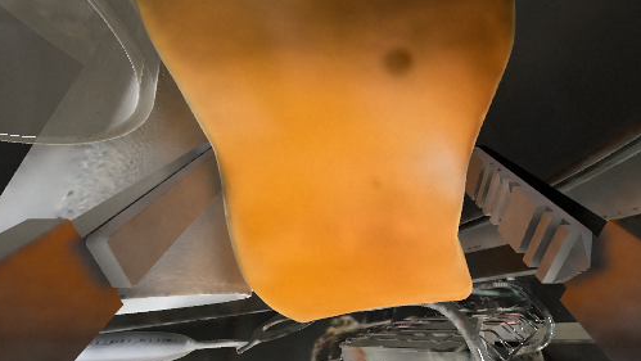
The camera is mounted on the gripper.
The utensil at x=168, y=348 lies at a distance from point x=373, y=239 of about 24.5 cm.
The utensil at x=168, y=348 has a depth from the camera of 23.0 cm.
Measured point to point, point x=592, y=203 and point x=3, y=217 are 22.6 cm apart.
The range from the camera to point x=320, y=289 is 8.2 cm.
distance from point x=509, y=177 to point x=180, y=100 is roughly 11.6 cm
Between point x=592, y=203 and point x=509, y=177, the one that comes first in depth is point x=509, y=177.
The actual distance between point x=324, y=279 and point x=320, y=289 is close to 0.5 cm.
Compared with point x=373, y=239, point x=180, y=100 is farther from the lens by 3.7 cm.
